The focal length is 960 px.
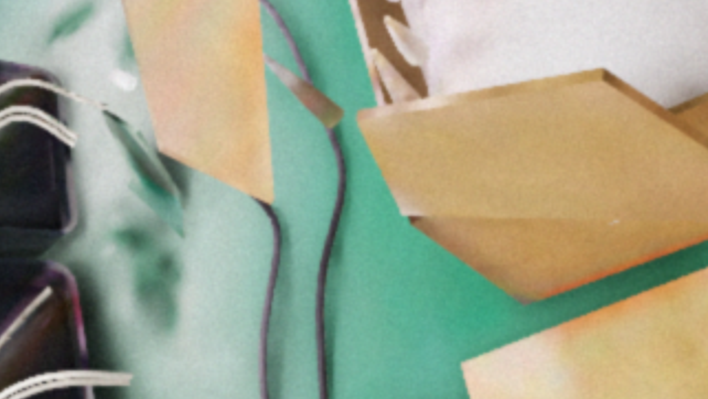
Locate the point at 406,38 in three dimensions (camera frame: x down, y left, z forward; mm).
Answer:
(-55, -18, 326)

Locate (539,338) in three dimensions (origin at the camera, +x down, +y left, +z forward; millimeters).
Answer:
(62, -82, 425)

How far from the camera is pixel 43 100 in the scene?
649 mm

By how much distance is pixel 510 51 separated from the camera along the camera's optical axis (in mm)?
348

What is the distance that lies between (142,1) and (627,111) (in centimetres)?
18.6

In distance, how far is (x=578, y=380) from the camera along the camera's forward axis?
0.410m

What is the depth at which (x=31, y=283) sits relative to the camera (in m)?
0.574

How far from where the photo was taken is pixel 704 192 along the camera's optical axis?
246 millimetres

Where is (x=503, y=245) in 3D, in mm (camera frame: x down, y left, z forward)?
(17, -57, 364)

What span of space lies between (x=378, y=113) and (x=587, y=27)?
12.1cm

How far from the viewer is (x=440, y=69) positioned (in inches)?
14.61

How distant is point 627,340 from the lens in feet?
1.327

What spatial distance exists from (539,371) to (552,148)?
0.662 feet

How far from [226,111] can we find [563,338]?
18.7 centimetres

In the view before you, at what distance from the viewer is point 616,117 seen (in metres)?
0.218

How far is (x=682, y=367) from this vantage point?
1.279ft
